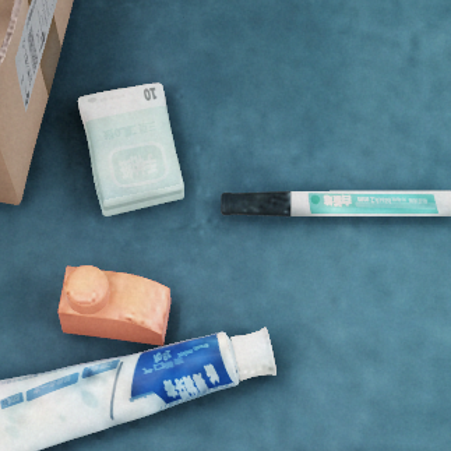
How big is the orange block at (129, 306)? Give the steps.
True span ≈ 6.6 cm
Edges: (61, 297), (168, 311)
Span in pixels = sqrt((168 - 61)^2 + (311 - 297)^2) = 108 px
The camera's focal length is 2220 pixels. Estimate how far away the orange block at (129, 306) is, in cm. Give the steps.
Distance = focal length * true span / span in pixels = 2220 * 6.6 / 108 = 135.7 cm
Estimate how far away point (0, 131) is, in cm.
131.1
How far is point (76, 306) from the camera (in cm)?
132.5
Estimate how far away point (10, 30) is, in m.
1.269
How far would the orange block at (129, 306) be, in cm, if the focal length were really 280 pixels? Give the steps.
Distance = focal length * true span / span in pixels = 280 * 6.6 / 108 = 17.1 cm
